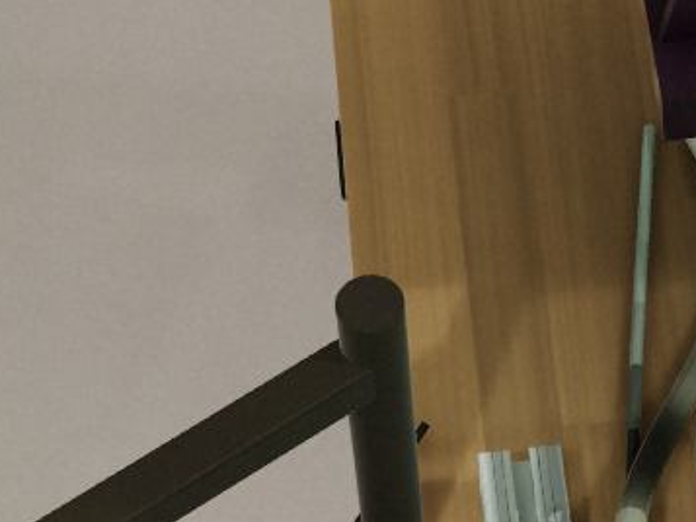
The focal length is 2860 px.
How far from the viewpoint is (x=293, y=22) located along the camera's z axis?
2.520m

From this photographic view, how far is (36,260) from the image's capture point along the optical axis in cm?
239.4

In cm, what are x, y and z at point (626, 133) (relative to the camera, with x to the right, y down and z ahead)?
(13.9, -6.4, 143.3)

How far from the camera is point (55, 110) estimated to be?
248.1 cm

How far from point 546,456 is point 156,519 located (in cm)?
23.2

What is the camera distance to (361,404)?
117.1cm

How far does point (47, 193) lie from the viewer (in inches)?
95.73

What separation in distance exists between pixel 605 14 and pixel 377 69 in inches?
4.78

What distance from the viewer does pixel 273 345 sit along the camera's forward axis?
7.658 feet

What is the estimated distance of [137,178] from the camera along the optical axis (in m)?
2.436

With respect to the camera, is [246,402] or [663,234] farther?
[663,234]

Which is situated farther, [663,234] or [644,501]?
[663,234]

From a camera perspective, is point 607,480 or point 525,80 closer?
point 607,480

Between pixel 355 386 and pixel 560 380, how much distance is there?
22.1 centimetres

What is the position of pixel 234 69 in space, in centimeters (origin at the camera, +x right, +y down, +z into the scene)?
(-9.9, -16.7, 249.5)

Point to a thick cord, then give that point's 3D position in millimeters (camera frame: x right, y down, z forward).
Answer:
(628,513), at (124, 112, 1266)

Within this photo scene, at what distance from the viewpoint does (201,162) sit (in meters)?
2.441

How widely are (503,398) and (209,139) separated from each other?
1.131 m
